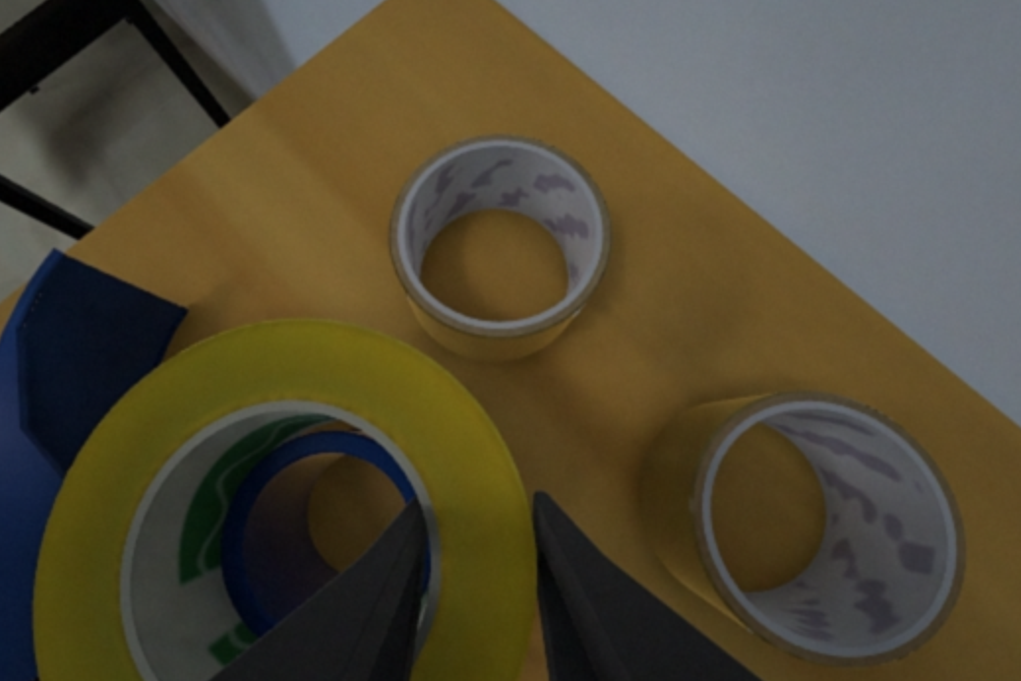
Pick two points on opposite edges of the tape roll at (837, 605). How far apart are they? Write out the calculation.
Real span ≈ 9.0 cm
Opposite edges: (735, 621), (881, 413)
Apparent span = √((881 − 735)² + (621 − 413)²) = 254 px
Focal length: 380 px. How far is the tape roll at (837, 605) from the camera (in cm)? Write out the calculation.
Distance = focal length × real span / apparent span = 380 × 9.0 / 254 = 13.5 cm
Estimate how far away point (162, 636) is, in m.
0.101
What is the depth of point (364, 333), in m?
0.107
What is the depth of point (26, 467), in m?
0.125
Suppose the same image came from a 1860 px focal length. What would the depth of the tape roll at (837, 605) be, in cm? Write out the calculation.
Distance = focal length × real span / apparent span = 1860 × 9.0 / 254 = 65.9 cm
